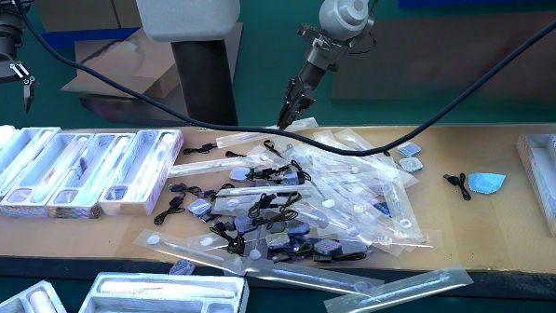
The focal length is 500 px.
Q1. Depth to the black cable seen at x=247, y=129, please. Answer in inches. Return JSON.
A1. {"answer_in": 25.3}

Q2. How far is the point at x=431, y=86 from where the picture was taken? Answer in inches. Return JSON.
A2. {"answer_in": 107.8}

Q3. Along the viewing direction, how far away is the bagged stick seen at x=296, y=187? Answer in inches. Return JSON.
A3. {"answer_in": 37.1}

